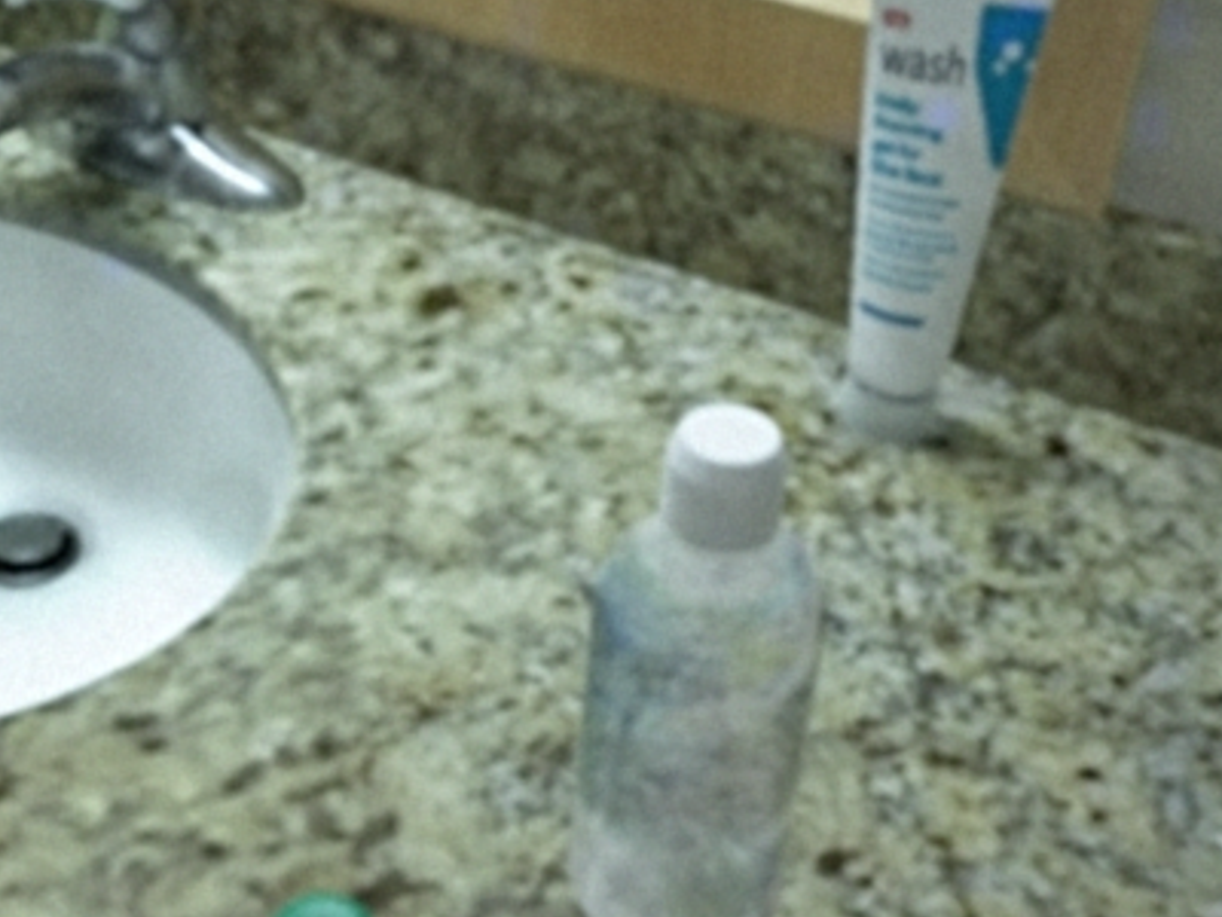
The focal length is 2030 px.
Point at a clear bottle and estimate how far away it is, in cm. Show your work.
Location: (685, 747)
Edge pixels: (587, 664), (812, 702)
Apparent span = √((812 - 587)² + (702 - 664)²) = 228 px
True span ≈ 5.9 cm
Distance = focal length · true span / apparent span = 2030 · 5.9 / 228 = 52.5 cm
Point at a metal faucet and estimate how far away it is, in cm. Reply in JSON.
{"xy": [96, 93], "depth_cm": 87.6}
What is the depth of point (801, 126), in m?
0.82
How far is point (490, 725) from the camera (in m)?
0.64
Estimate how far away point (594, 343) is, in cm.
83.0
